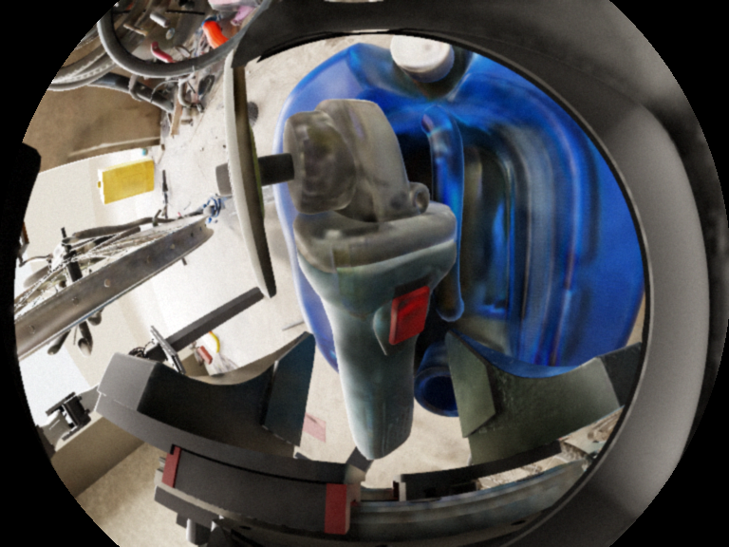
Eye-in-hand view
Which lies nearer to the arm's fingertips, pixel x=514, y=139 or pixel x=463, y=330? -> pixel x=463, y=330
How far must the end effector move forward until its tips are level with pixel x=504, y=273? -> approx. 38 mm
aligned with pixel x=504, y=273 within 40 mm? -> nope
